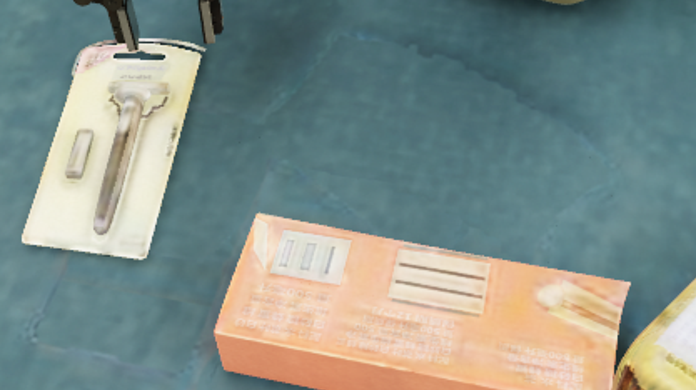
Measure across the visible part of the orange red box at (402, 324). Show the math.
Real span ≈ 22.6 cm
Opposite edges: (227, 291), (614, 364)
Span in the image = √((614 - 227)² + (364 - 291)²) = 394 px
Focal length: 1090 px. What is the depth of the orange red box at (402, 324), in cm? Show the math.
Distance = focal length × real span / span in the image = 1090 × 22.6 / 394 = 62.5 cm
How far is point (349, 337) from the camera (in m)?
0.637
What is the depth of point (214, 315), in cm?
71.5
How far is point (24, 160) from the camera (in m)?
0.802
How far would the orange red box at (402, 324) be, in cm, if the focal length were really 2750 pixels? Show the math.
Distance = focal length × real span / span in the image = 2750 × 22.6 / 394 = 157.7 cm
